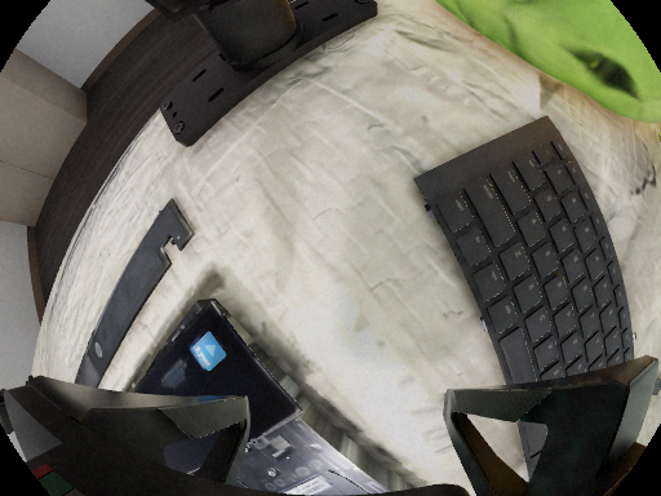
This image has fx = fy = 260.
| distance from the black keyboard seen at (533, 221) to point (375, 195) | 3.7 inches |
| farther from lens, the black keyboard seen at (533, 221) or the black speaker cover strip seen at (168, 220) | the black speaker cover strip |
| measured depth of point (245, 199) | 5.9 inches |
